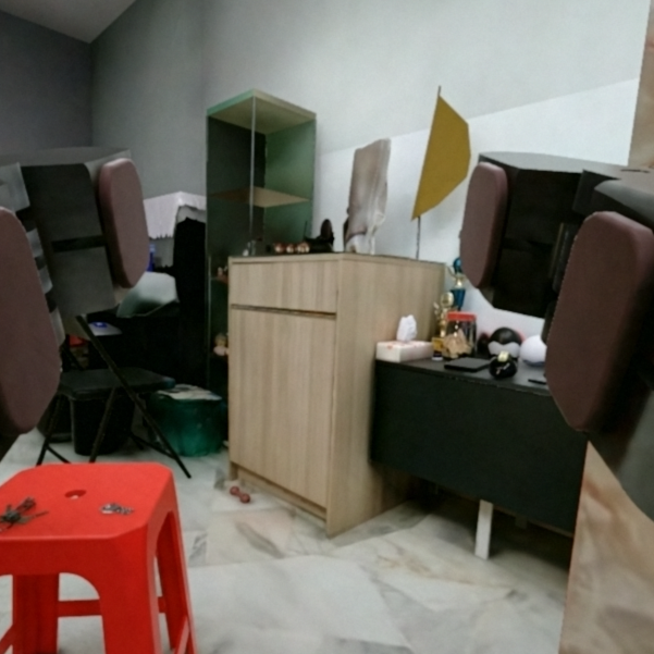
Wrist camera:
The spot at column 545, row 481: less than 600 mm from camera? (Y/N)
N
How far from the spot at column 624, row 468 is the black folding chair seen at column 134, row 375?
approximately 2011 mm
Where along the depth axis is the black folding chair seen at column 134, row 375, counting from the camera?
approximately 1886 mm
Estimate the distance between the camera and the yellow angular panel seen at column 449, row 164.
approximately 1714 mm
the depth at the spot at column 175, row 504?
approximately 884 mm
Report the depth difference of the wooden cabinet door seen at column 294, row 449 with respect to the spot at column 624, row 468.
approximately 1531 mm
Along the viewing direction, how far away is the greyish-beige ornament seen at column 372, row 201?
approximately 1735 mm
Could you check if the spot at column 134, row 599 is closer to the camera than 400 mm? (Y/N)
N
